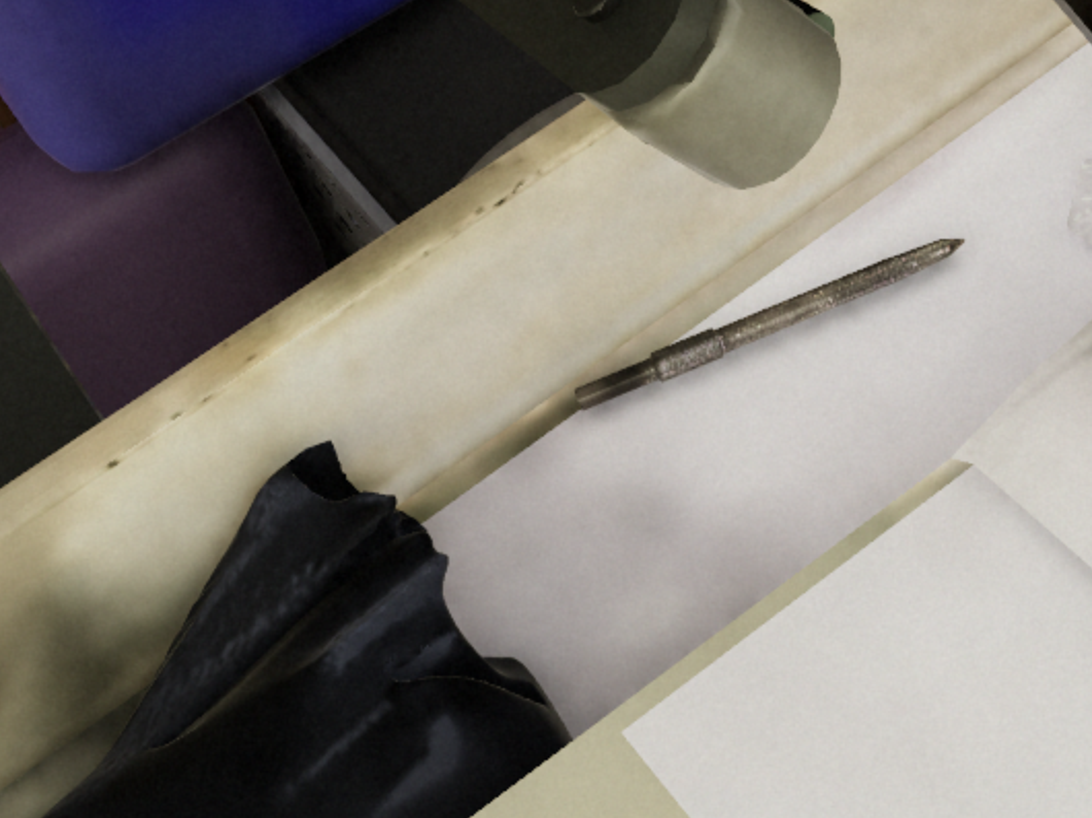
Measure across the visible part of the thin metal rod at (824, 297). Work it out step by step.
Physical size ≈ 14.9 cm
Endpoints: (579, 400), (963, 239)
Apparent size = √((963 − 579)² + (400 − 239)²) = 416 px
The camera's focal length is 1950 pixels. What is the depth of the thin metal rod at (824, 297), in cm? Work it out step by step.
Depth = focal length × physical size ÷ apparent size = 1950 × 14.9 ÷ 416 = 69.8 cm
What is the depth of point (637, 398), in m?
0.689
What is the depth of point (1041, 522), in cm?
41.1
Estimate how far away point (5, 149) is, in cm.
144.5
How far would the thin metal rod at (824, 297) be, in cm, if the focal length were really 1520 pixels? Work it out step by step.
Depth = focal length × physical size ÷ apparent size = 1520 × 14.9 ÷ 416 = 54.4 cm
